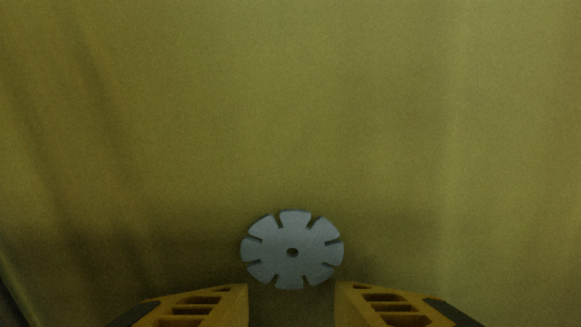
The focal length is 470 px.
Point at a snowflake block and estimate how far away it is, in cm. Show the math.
Location: (295, 219)
Edge pixels: (240, 249), (344, 249)
Span in the image = 344 - 240 = 104 px
Real span ≈ 3.3 cm
Distance from the camera = focal length * real span / span in the image = 470 * 3.3 / 104 = 14.9 cm
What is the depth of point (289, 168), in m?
0.138
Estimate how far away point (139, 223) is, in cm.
14.8
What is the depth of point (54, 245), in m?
0.153
